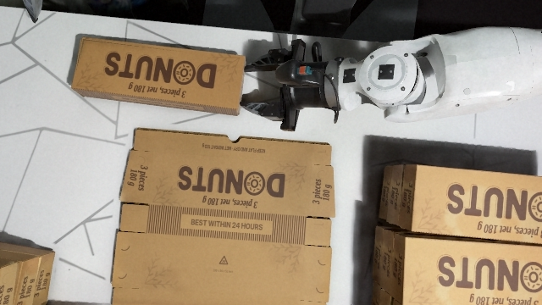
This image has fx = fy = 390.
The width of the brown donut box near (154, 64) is 104 mm.
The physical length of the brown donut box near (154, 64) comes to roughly 283 mm.
